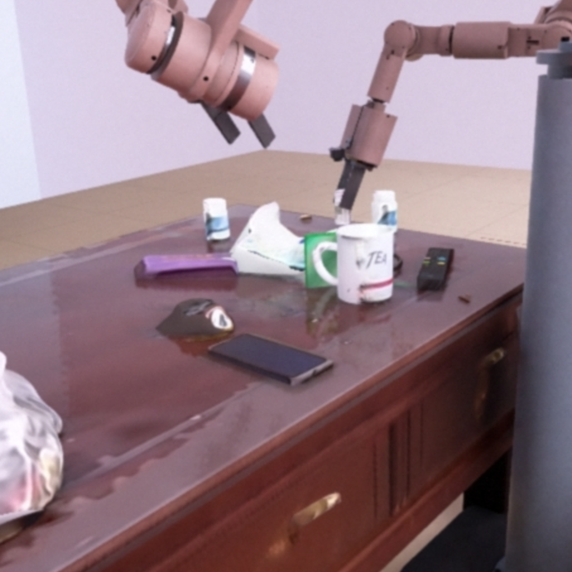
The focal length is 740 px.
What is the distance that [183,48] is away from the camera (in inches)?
26.59

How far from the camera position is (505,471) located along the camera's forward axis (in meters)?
1.330

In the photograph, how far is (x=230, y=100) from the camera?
2.354ft

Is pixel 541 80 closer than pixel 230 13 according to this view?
No

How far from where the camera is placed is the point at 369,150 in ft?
4.520

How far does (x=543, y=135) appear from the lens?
91.6cm

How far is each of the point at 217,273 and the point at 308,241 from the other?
17.4 centimetres

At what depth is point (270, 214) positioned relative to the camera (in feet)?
4.040

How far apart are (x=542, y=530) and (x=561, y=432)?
0.522 ft

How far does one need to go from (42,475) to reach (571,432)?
2.217 ft

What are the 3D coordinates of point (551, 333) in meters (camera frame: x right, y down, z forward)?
(0.336, 0.061, 0.962)

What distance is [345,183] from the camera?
4.858 ft

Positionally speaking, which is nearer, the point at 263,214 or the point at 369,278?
the point at 369,278

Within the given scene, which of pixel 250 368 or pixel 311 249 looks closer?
pixel 250 368

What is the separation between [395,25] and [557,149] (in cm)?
60.0

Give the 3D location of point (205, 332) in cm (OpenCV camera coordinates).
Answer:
(-10.6, 6.1, 97.1)

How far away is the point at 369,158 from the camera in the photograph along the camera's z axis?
1381 millimetres
